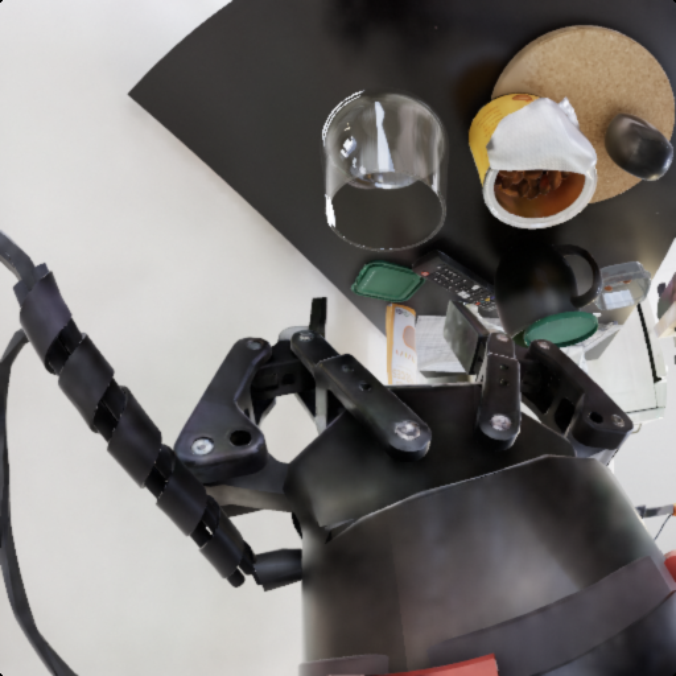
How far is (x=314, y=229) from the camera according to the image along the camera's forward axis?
35.3 cm

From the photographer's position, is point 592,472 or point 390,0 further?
point 390,0

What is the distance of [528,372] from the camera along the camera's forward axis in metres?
0.121

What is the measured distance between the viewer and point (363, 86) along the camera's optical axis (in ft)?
0.622

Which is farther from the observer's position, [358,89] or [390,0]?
[358,89]

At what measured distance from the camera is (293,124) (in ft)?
0.740

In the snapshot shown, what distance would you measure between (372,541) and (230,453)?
0.140ft

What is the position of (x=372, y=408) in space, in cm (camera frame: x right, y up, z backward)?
(0.9, -1.8, -8.1)

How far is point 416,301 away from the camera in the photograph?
494mm

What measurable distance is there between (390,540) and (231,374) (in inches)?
2.87

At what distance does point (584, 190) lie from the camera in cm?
17.0

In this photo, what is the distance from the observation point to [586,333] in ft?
0.959

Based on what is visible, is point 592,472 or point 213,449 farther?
point 213,449

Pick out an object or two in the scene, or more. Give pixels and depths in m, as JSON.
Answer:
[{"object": "green lid", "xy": [396, 279], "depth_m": 0.429}, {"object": "clear container", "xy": [367, 140], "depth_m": 0.154}, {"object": "orange food can", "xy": [501, 141], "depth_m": 0.152}, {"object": "black mug", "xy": [534, 288], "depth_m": 0.293}]

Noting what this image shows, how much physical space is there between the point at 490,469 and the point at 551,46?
9.85 inches

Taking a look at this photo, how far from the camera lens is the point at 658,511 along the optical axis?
498 mm

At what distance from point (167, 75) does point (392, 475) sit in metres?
0.292

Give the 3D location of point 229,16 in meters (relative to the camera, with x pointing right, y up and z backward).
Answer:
(-0.072, 0.212, -0.133)
